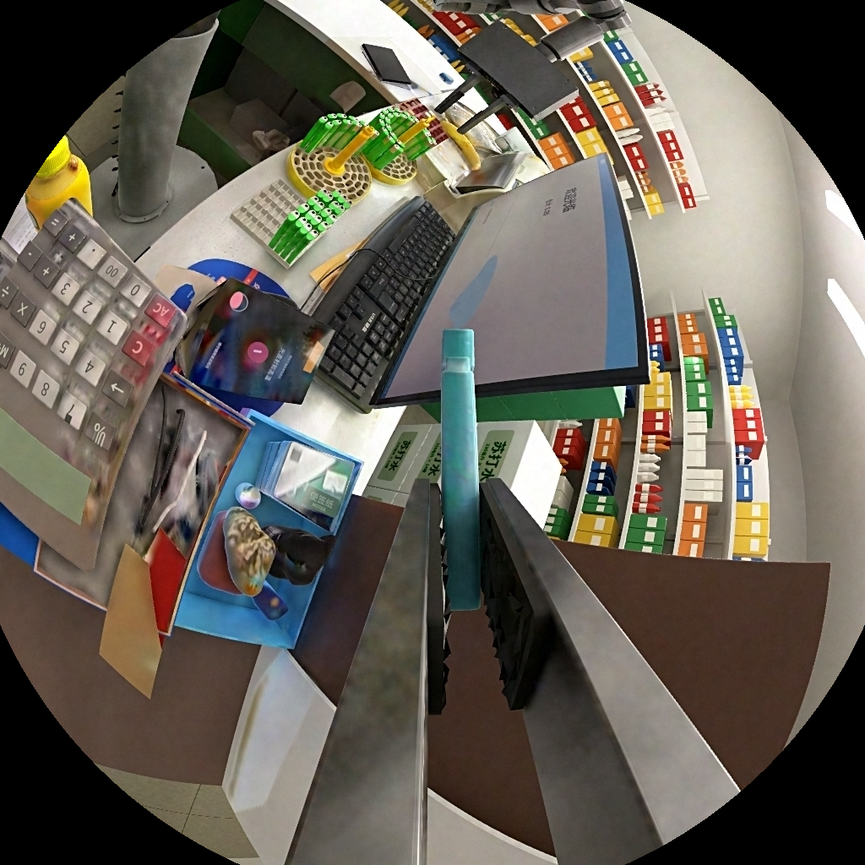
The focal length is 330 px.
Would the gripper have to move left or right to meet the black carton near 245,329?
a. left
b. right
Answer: a.
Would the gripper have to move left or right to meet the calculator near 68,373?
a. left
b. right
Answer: a.
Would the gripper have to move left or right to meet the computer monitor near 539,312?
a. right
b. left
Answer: a.
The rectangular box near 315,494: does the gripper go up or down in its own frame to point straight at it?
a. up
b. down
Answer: b.
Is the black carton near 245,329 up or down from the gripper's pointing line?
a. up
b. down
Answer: a.
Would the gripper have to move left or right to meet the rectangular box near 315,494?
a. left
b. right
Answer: a.
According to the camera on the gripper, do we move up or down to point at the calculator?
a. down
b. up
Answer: b.
